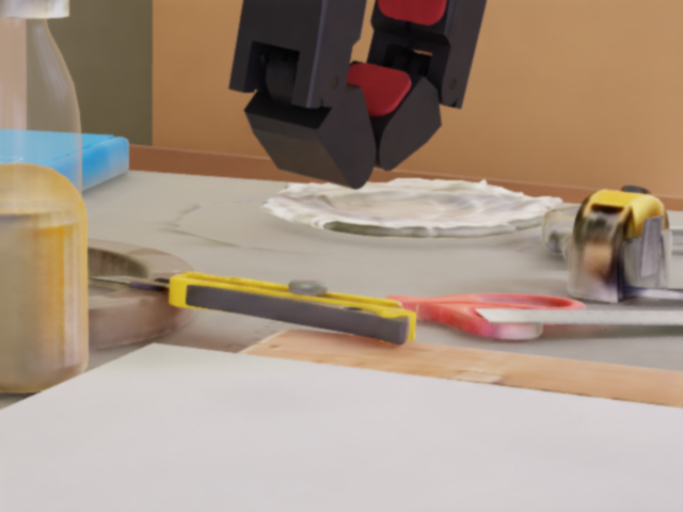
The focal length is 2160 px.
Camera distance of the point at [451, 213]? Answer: I'd estimate 1.43 metres.
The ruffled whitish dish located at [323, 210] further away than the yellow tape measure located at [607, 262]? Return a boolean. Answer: True
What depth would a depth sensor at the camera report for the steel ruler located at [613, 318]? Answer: It's about 1.12 metres away.
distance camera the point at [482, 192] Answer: 1.48 metres from the camera.
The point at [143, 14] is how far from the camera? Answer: I'd estimate 2.71 metres.
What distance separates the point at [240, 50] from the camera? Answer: Estimated at 0.91 metres.
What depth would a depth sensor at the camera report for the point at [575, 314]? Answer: Approximately 1.12 metres.
